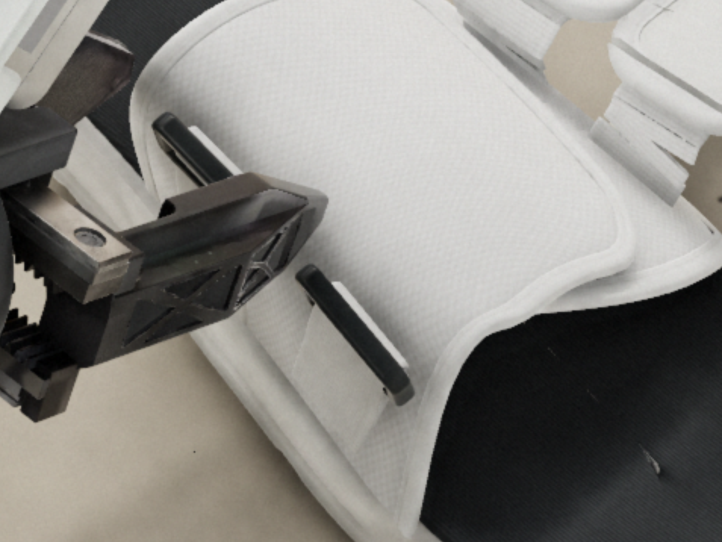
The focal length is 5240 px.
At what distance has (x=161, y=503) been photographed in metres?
1.07

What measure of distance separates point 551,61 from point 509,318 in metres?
0.13

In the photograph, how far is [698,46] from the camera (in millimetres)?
1088

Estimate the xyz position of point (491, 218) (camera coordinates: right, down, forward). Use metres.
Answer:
(0.026, -0.010, 1.049)

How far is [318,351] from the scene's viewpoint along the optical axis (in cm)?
104.6

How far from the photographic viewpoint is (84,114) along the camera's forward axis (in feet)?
3.42

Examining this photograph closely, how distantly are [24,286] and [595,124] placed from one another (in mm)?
124

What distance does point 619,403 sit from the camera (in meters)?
1.07

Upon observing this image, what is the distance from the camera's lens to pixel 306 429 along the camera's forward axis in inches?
41.69

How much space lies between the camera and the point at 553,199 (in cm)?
105.9

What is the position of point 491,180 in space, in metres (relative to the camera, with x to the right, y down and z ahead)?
(0.026, -0.018, 1.055)

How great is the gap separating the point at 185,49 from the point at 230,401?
7.9 cm

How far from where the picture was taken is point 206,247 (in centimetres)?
98.4

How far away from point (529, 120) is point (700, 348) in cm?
5.9
